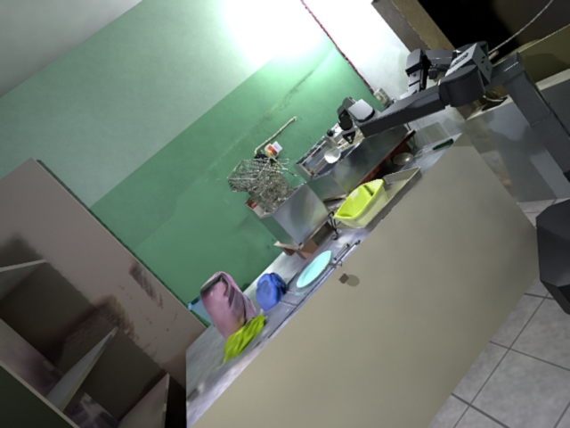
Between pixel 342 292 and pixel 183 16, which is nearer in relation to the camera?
pixel 342 292

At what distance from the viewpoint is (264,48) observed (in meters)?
2.531

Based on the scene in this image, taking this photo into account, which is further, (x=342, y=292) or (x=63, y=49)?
(x=63, y=49)

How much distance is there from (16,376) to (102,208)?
1273 millimetres

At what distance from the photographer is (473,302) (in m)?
1.732

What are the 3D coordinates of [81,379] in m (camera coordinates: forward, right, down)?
(1.382, -0.815, 0.662)

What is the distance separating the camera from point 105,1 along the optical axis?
207.4 cm

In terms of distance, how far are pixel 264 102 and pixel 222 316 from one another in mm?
1566

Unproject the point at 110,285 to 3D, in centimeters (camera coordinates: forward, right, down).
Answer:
(213.9, -108.0, 44.5)

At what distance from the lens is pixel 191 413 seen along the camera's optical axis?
4.698 feet

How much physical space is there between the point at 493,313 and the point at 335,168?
1.106 meters

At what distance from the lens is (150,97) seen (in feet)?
7.575

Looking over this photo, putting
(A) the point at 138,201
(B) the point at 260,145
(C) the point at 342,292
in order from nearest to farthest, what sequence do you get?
(C) the point at 342,292, (A) the point at 138,201, (B) the point at 260,145

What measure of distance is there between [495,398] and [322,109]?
2.054m

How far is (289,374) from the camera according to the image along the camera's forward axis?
4.768 feet

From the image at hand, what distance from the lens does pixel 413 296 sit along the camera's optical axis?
1638mm

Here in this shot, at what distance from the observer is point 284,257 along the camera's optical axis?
2.318 metres
